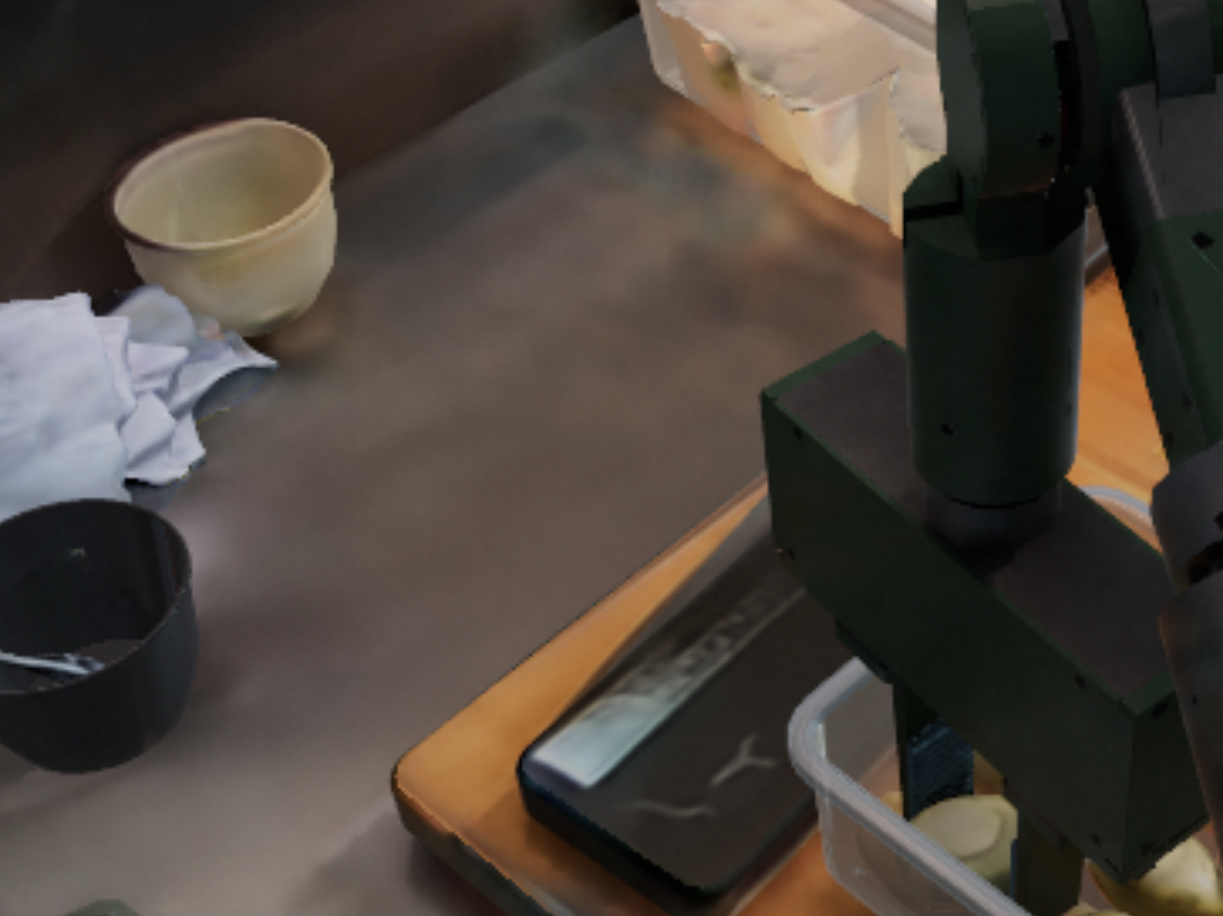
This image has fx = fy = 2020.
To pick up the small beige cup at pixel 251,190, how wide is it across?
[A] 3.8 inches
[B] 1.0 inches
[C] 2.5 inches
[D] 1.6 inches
A

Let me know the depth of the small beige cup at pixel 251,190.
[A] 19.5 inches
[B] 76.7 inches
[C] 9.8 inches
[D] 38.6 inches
D

